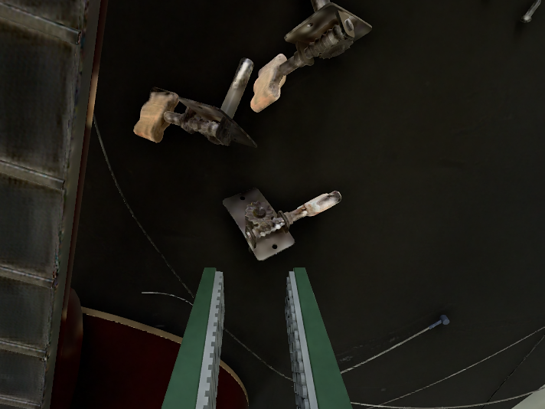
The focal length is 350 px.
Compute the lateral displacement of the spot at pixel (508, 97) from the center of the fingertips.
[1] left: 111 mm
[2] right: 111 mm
[2] right: 111 mm
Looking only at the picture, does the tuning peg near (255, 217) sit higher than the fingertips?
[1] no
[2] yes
[2] yes
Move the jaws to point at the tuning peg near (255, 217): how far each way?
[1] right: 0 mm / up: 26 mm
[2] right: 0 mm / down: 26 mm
[1] right: 0 mm / up: 26 mm
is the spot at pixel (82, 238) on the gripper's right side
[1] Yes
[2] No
[2] No
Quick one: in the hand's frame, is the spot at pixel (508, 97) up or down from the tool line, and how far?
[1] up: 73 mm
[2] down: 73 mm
[1] up: 73 mm
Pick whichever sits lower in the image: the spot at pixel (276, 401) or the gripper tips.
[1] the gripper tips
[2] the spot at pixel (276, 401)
[2] the spot at pixel (276, 401)
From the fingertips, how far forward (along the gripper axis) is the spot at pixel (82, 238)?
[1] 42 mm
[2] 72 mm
[1] 42 mm
